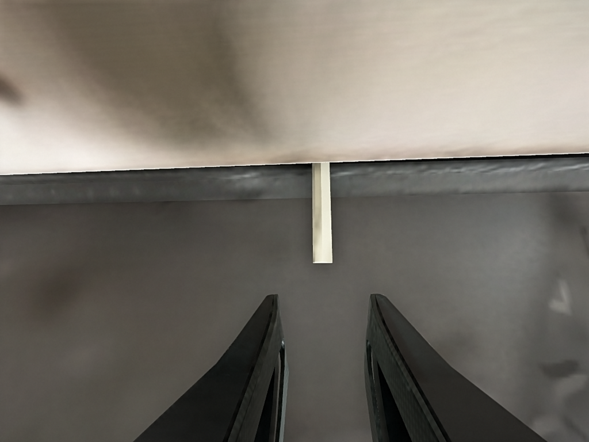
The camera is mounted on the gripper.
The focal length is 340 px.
- How far off is the spot at (480,109) from whoever took this picture (meters)? Digits only.
= 0.114
- I need the actual distance from the spot at (191,58) to the spot at (42,94), not the on-screen one. [meters] Digits only.
= 0.052
- What is the direct line distance between the spot at (480,109) and the spot at (512,98) (meters)? Digits only.
= 0.009
- Say the depth of the spot at (512,98). [meters] Digits only.
= 0.110
